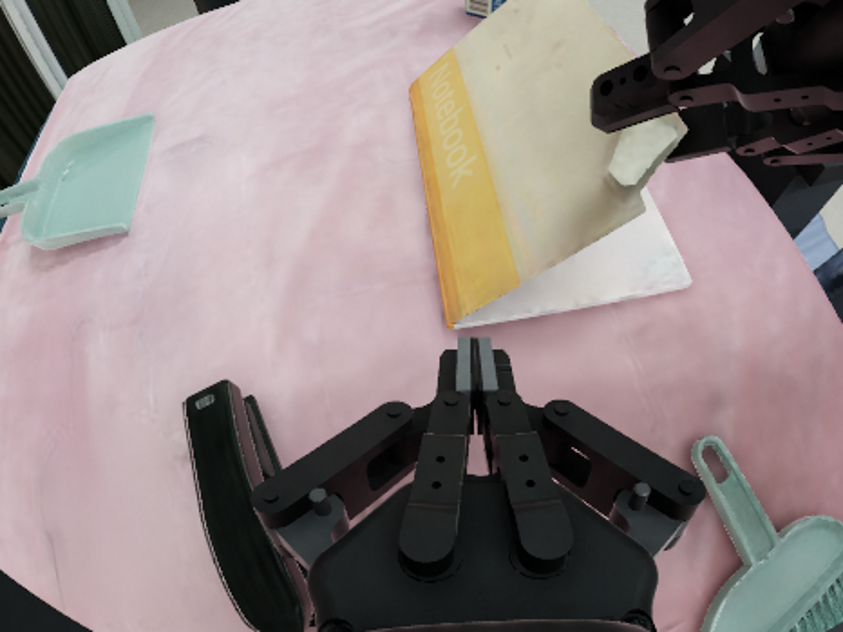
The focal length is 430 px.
gripper-frame in-plane fingertip move to the thin booklet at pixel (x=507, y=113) - 2 cm right, 9 cm up
wrist cam up-down from the gripper's centerline to the green dustpan - 6 cm up
the spot at pixel (x=534, y=225) position wrt fingertips - 3 cm right, 4 cm up, 5 cm forward
TCP lateral offset to the green dustpan - 38 cm left
tip-to-spot at pixel (x=767, y=196) offset - 29 cm right, 3 cm up, 20 cm forward
left-right and up-down from the gripper axis to the spot at pixel (x=570, y=66) - 6 cm right, 12 cm up
the thin booklet forward separation from fingertips along the approach axis - 11 cm
the green dustpan offset from the gripper tips along pointing direction - 16 cm
